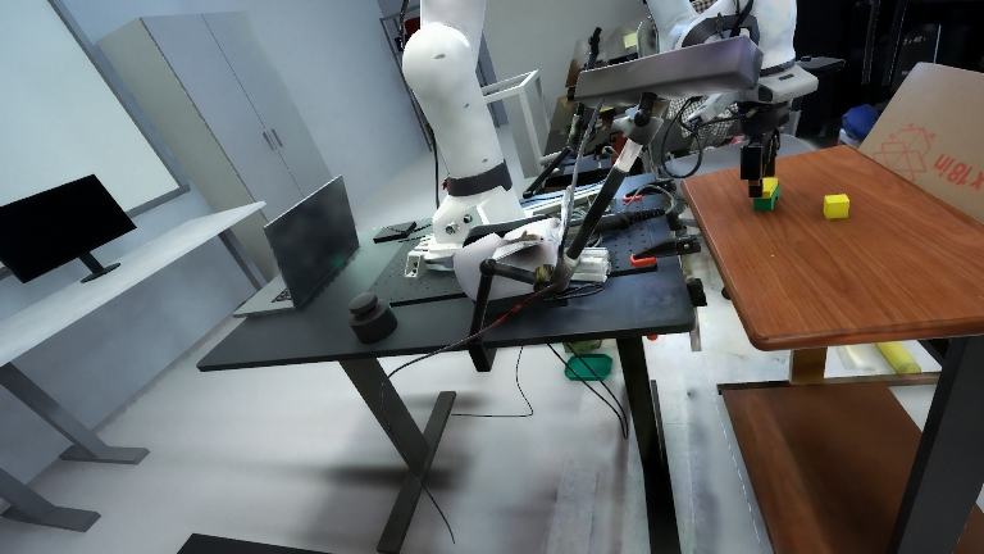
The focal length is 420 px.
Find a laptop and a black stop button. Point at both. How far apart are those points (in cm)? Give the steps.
Laptop: at (317, 244), depth ≈ 103.5 cm
Black stop button: at (369, 314), depth ≈ 76.2 cm
Offset in the image plane ≈ 25.8 cm
Depth offset = 103.5 - 76.2 = 27.3 cm
Total distance = √(offset in the image plane² + depth offset²) = √(25.8² + 27.3²) = 37.6 cm
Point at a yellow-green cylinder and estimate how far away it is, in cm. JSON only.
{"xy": [888, 349], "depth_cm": 124.8}
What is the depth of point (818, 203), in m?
0.765
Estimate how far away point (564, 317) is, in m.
0.669
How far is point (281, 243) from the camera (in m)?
0.913
